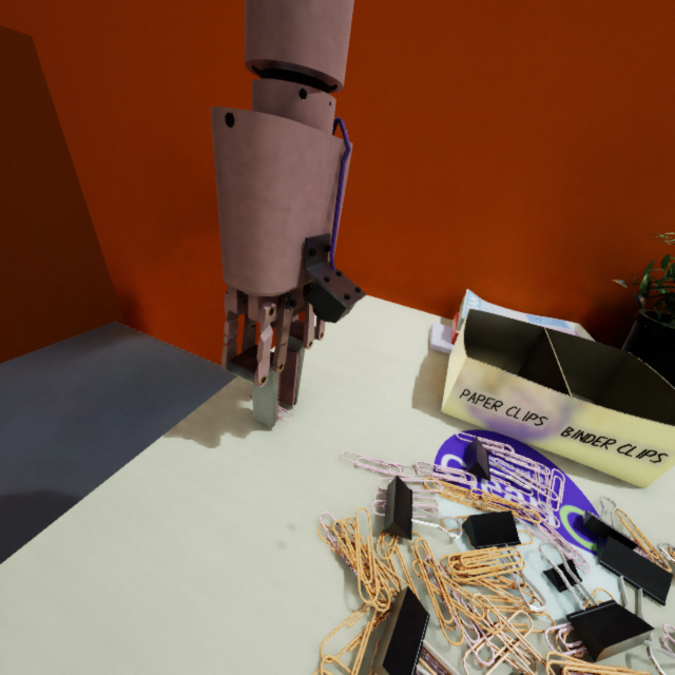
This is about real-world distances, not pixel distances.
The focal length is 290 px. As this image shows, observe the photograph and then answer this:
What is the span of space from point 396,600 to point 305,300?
17.9cm

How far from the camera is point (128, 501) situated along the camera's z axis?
0.582ft

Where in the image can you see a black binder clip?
(402, 502)

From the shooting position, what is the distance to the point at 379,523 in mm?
189

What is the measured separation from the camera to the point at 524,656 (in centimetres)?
14.4

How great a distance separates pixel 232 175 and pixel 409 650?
0.748 ft

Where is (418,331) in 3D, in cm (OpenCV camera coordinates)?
(12.3, -0.9, 43.9)

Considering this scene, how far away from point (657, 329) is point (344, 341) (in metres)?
0.353

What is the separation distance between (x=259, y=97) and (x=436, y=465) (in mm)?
259

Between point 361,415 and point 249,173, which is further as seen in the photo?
point 361,415

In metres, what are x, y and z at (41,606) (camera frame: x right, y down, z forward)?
(-0.137, 0.125, 0.134)

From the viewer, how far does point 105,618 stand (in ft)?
0.439

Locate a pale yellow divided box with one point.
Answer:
(574, 380)

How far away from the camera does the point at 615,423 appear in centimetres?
22.3

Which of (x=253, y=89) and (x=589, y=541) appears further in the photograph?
(x=589, y=541)

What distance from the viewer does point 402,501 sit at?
0.188 metres

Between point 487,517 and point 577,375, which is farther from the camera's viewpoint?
point 577,375

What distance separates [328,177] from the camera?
161 millimetres

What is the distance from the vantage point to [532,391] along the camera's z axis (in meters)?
0.239
